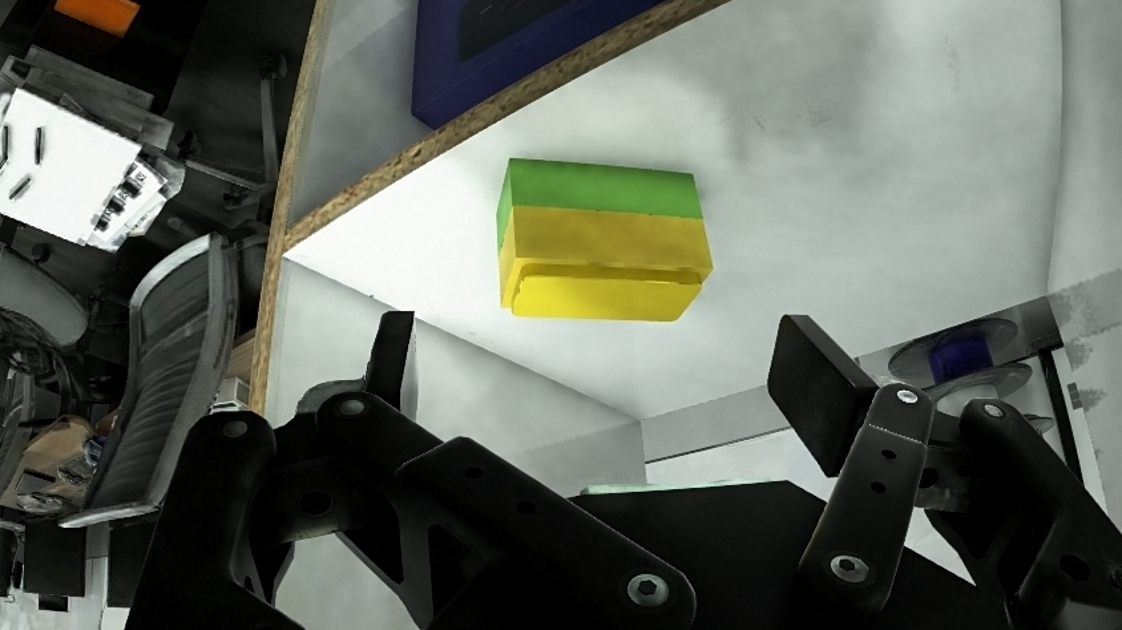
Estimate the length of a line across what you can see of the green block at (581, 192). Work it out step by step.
True size ~ 6.7 cm
Opposite edges: (497, 208), (689, 173)
Apparent size = sqrt((689 - 497)**2 + (208 - 173)**2) = 195 px
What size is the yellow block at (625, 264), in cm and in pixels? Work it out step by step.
True size ~ 6.9 cm
Opposite edges: (498, 260), (713, 267)
Apparent size = sqrt((713 - 498)**2 + (267 - 260)**2) = 215 px
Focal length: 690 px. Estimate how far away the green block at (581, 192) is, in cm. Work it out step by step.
Distance = focal length * true size / apparent size = 690 * 6.7 / 195 = 23.7 cm
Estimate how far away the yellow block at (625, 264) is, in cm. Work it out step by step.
Distance = focal length * true size / apparent size = 690 * 6.9 / 215 = 22.1 cm
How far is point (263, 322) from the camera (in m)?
0.25
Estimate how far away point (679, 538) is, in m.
0.09
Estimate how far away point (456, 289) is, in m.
0.29
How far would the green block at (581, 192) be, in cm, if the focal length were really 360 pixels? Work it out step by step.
Distance = focal length * true size / apparent size = 360 * 6.7 / 195 = 12.4 cm
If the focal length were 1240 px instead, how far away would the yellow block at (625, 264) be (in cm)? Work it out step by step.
Distance = focal length * true size / apparent size = 1240 * 6.9 / 215 = 39.8 cm
